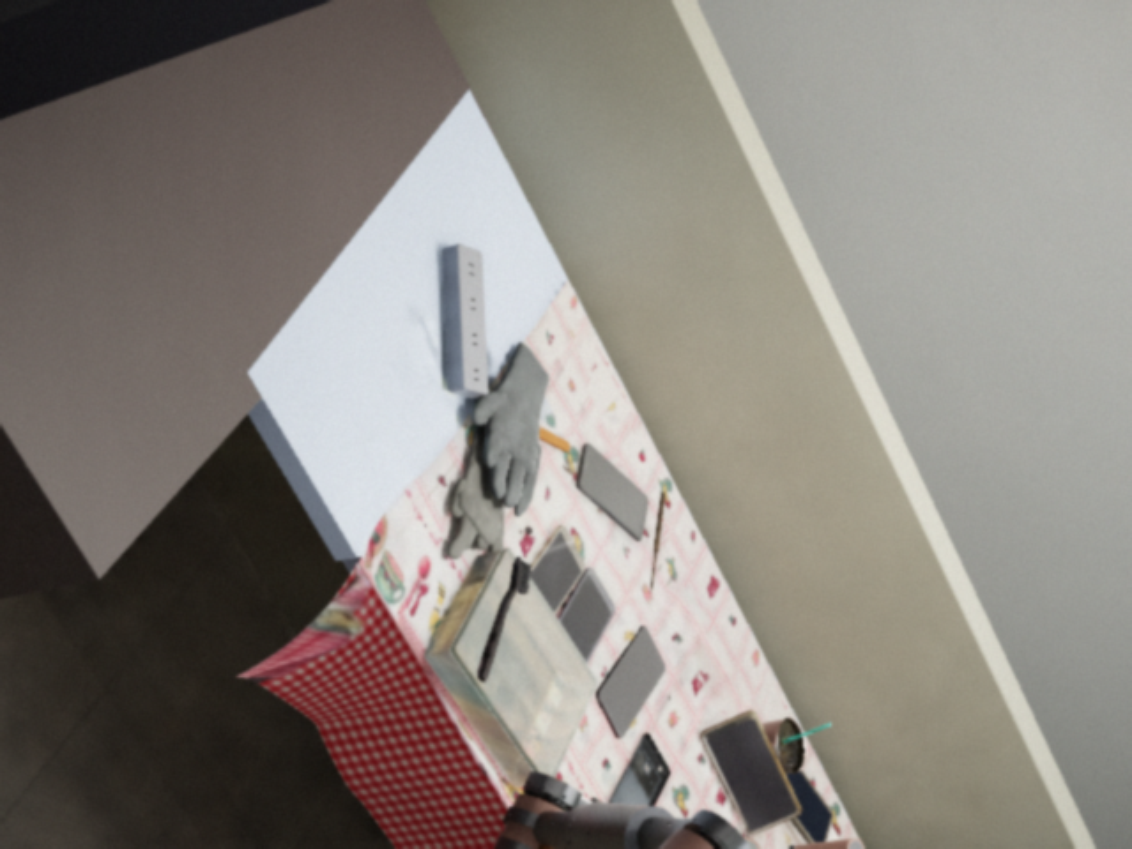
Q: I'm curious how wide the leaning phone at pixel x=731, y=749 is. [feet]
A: 0.3 ft
